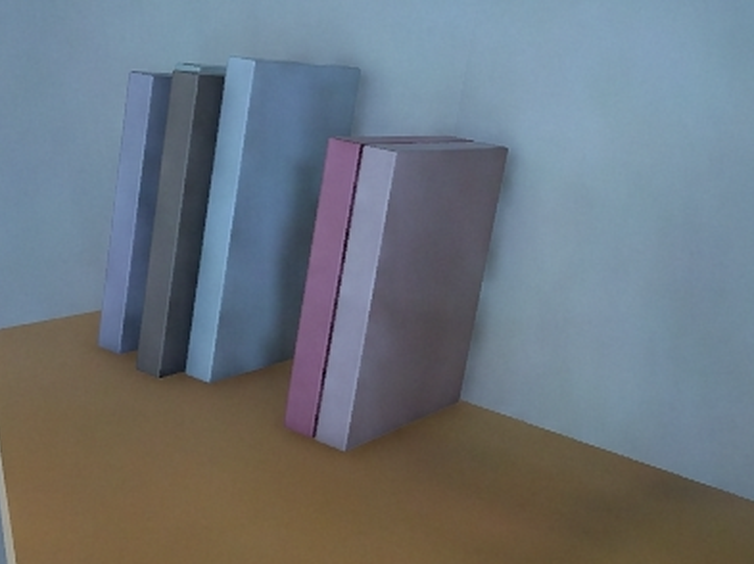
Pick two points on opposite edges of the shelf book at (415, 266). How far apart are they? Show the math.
Actual size ≈ 20.5 cm
Edge pixels: (388, 433), (436, 144)
Apparent size = √((436 − 388)² + (433 − 144)²) = 293 px
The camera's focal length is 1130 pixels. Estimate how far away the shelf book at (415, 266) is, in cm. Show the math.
Distance = focal length × actual size ÷ apparent size = 1130 × 20.5 ÷ 293 = 79.1 cm
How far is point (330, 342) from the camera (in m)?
0.747
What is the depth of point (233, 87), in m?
0.799
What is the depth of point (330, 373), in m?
0.743
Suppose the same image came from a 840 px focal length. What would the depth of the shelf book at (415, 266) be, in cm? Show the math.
Distance = focal length × actual size ÷ apparent size = 840 × 20.5 ÷ 293 = 58.8 cm
